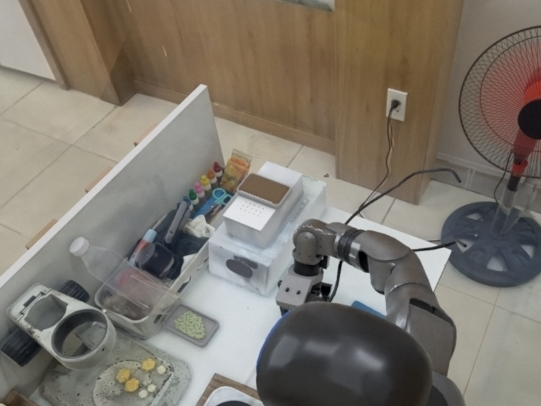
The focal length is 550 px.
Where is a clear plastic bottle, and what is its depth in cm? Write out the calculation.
Pixel: (105, 258)
Edge pixels: (112, 288), (129, 262)
Size in pixels = √((129 − 112)² + (288 − 262)²) = 31 px
True size ≈ 5.3 cm
Distance from the camera = focal length × true size / size in pixels = 550 × 5.3 / 31 = 94.0 cm
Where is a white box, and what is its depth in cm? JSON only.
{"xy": [252, 260], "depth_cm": 104.3}
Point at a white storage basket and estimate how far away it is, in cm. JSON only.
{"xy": [200, 266], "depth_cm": 110.8}
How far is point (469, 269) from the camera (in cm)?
193.5
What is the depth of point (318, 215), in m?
1.196
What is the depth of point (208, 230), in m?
1.126
